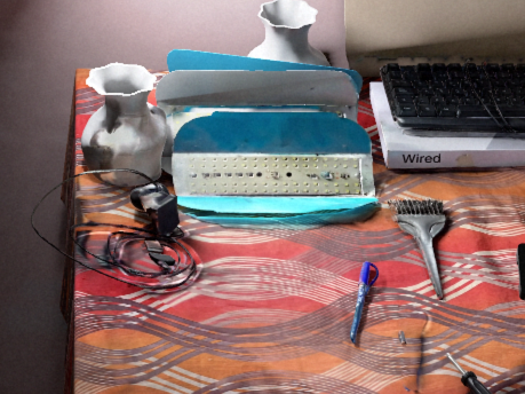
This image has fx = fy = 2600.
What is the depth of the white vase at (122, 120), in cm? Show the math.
Physical span ≈ 9.4 cm
Endpoints: (89, 118), (166, 124)
Span in the image = √((166 - 89)² + (124 - 118)²) = 77 px
Depth = focal length × physical span / span in the image = 2600 × 9.4 / 77 = 317.4 cm
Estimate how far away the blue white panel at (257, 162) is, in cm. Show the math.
Physical span ≈ 24.1 cm
Endpoints: (171, 162), (372, 162)
Span in the image = 372 - 171 = 201 px
Depth = focal length × physical span / span in the image = 2600 × 24.1 / 201 = 311.7 cm
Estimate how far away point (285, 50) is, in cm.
320.7
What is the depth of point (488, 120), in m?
3.18
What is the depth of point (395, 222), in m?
3.05
